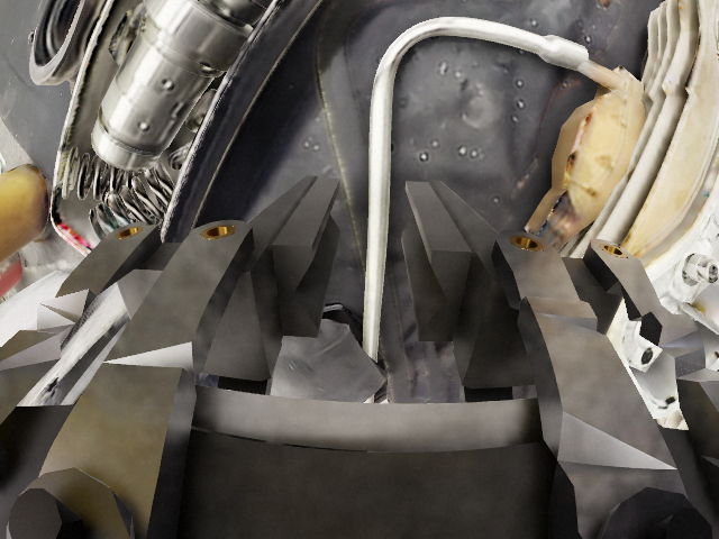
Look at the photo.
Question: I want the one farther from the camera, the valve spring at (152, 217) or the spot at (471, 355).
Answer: valve spring at (152, 217)

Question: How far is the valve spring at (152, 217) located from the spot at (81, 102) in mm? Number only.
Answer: 59

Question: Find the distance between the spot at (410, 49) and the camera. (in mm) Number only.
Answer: 104

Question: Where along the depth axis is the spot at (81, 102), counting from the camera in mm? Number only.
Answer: 82

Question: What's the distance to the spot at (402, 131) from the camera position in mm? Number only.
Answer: 120

